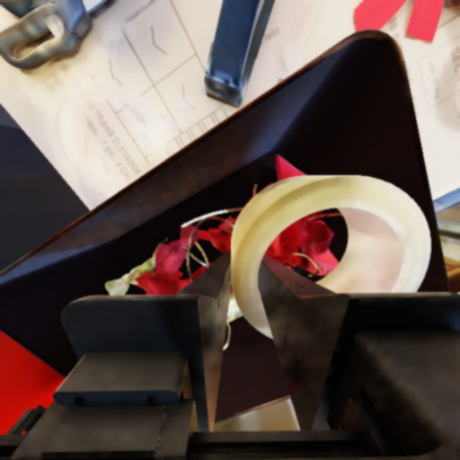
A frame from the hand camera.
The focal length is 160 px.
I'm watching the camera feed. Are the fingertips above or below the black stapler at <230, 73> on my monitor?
below
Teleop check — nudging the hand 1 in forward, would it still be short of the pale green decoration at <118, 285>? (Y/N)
Y
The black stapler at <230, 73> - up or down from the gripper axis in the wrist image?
up
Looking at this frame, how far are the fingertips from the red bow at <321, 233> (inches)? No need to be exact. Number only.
4
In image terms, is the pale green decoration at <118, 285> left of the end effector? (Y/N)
Y
